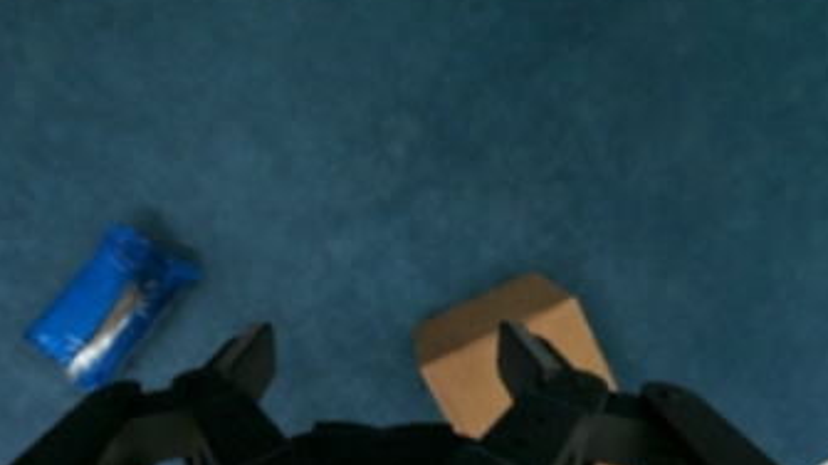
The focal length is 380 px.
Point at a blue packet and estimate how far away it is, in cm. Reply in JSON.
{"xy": [134, 302], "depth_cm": 23.5}
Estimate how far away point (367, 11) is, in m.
0.224
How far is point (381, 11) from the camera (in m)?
0.224
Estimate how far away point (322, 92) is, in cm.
23.5
